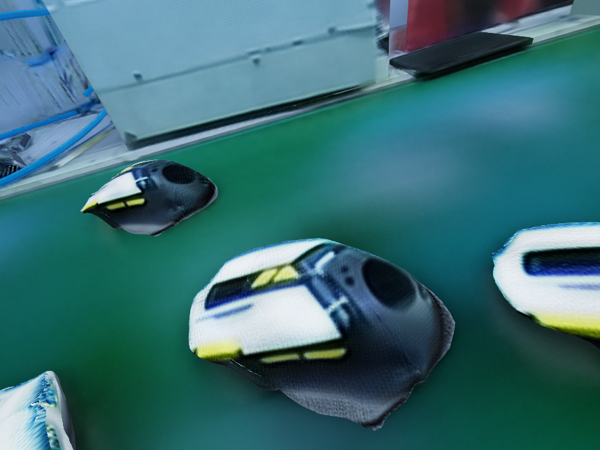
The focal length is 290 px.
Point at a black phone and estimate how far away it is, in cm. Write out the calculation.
Position in the image: (457, 57)
Opposite edges: (400, 69), (513, 35)
Size in the image = √((513 − 400)² + (69 − 35)²) = 118 px
Physical size ≈ 16.3 cm
Depth = focal length × physical size / size in the image = 290 × 16.3 / 118 = 40.1 cm
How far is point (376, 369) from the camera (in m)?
0.117
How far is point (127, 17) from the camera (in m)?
0.288
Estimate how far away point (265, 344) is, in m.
0.116
